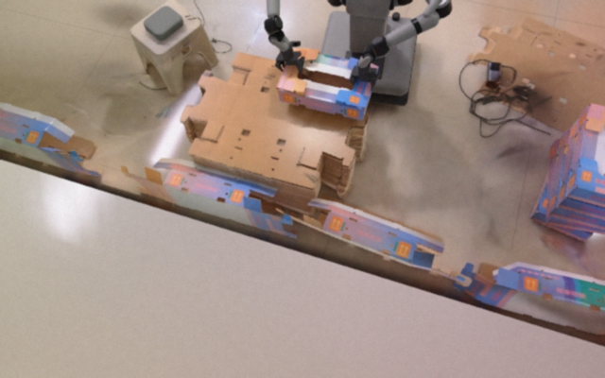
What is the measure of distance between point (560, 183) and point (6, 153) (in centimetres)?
272.1

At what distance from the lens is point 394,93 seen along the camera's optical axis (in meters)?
2.615

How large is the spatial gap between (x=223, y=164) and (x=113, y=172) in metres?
0.711

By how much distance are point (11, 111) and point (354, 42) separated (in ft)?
5.669

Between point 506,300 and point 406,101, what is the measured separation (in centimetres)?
107.2

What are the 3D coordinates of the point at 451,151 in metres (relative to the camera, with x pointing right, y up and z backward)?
(0.740, 0.186, -2.615)

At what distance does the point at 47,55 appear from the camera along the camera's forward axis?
120.99 inches

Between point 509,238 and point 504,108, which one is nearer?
point 509,238

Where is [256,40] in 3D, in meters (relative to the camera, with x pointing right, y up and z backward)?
(-0.263, 0.853, -3.013)

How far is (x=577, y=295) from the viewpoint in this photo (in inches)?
80.15

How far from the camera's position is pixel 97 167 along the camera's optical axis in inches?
106.96

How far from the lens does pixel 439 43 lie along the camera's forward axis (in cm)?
291.1

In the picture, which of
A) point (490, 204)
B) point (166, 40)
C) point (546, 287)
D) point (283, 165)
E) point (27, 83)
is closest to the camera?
point (546, 287)

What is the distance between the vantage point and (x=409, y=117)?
271.7 cm

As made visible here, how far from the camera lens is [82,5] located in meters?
3.230

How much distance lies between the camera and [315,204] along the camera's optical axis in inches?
89.97

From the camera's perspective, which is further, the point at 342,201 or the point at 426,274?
the point at 342,201
